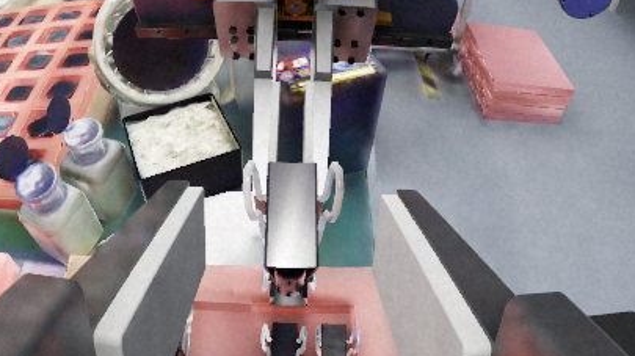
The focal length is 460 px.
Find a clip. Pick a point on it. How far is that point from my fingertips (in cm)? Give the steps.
Where the fingertips would meet: at (291, 231), depth ≈ 8.9 cm
Clip: at (287, 236), depth ≈ 12.6 cm
Forward = object depth − fingertip depth = 12.6 − 8.9 = 3.7 cm
Right of the fingertips ≈ -0.1 cm
Down from the fingertips ≈ 0.7 cm
Total distance = √(forward² + right² + down²) = √(3.7² + (-0.1)² + 0.7²) = 3.8 cm
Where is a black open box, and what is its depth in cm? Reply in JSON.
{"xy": [215, 182], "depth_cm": 43.9}
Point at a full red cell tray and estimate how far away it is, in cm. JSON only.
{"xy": [7, 198], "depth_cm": 41.3}
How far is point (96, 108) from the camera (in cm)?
53.7
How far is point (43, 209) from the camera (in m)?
0.343
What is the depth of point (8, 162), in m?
0.326
